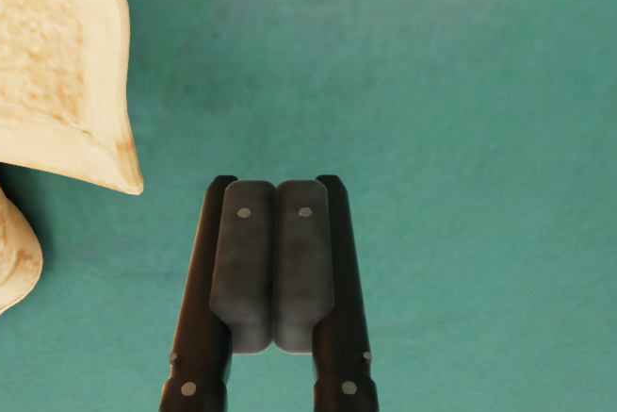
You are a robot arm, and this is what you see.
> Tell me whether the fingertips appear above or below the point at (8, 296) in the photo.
above
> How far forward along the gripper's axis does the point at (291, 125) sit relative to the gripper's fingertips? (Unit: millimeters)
69
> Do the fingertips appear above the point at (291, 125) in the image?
no
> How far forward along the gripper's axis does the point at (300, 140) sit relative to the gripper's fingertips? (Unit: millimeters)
69
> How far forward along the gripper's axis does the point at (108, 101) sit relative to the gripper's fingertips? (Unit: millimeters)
8
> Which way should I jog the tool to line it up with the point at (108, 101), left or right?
left
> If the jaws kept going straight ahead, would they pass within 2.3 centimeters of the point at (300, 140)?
no
